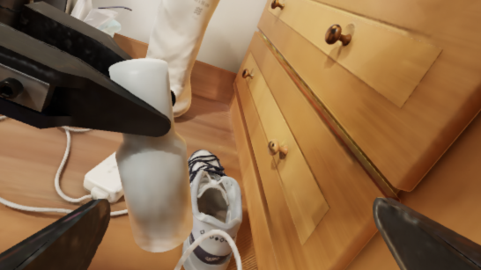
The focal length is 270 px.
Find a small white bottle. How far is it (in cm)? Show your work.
Pixel: (159, 190)
Edge pixels: (115, 158), (186, 152)
Span in the image = √((186 - 115)² + (158 - 152)²) = 71 px
True span ≈ 2.6 cm
Depth = focal length · true span / span in the image = 270 · 2.6 / 71 = 9.9 cm
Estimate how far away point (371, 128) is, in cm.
29.7
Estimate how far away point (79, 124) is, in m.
0.085
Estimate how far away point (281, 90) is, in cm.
56.0
